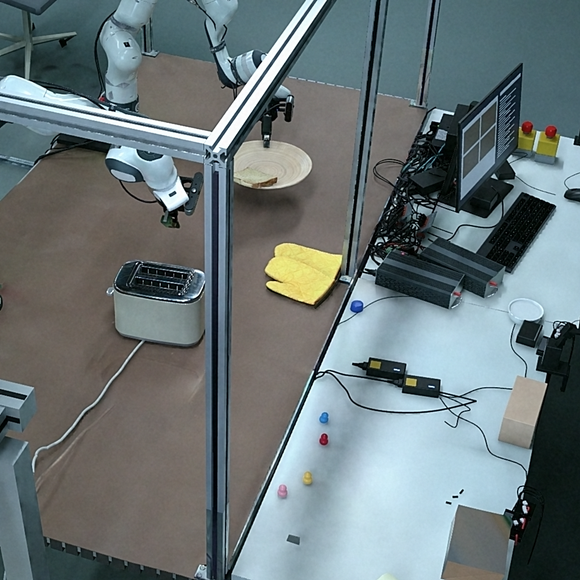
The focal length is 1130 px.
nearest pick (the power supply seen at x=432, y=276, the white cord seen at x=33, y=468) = the white cord
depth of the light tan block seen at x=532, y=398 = 3.01 metres
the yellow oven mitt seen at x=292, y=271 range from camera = 3.47 metres
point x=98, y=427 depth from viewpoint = 2.96 metres
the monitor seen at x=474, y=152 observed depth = 3.65 metres
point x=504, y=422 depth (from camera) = 2.96 metres
